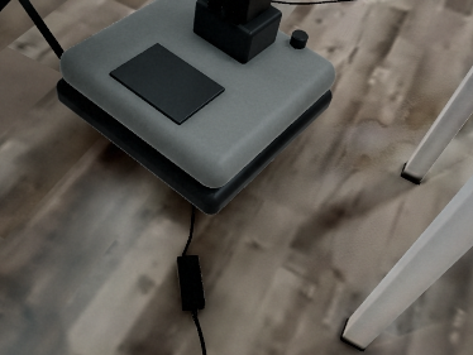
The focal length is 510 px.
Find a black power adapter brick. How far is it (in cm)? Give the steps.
Position in the image: (189, 274)
Opposite edges: (187, 255), (194, 309)
Span in pixels = √((194 − 187)² + (309 − 255)²) = 54 px
Actual span ≈ 11.5 cm
Depth = focal length × actual span ÷ span in pixels = 510 × 11.5 ÷ 54 = 108.6 cm
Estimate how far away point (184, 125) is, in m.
1.023
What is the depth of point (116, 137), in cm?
112.1
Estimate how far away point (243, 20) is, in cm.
109.0
